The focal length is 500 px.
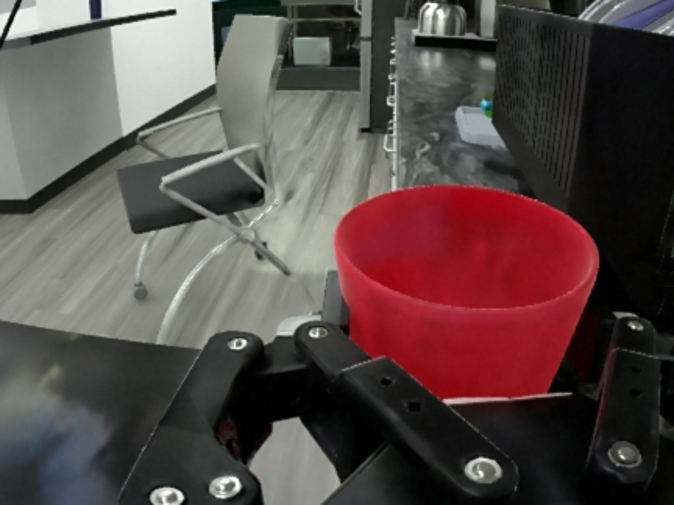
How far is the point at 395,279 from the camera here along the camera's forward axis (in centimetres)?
17.9

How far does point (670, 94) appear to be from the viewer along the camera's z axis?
0.188 metres

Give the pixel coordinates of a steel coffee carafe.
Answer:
[445, 7]

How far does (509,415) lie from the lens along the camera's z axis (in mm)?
91

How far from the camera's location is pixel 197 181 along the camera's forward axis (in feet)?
4.706

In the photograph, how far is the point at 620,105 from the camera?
0.639 ft

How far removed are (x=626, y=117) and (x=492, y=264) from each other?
0.334 feet

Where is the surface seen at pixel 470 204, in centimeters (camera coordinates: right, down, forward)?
(4.7, -1.7, 17.3)

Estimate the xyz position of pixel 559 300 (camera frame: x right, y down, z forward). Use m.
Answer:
(0.052, 0.011, 0.109)

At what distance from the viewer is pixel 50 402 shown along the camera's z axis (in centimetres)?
25.9

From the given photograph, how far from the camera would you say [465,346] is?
113 mm

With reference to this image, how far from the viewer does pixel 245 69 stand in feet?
4.759

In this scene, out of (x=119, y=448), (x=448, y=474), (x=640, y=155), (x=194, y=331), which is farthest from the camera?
(x=194, y=331)

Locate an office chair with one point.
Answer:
[244,117]

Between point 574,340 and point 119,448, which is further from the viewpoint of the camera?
point 119,448

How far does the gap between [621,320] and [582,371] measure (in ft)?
0.077

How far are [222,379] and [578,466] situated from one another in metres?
0.071

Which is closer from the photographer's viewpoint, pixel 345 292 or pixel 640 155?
pixel 345 292

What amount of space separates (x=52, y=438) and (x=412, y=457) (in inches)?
9.56
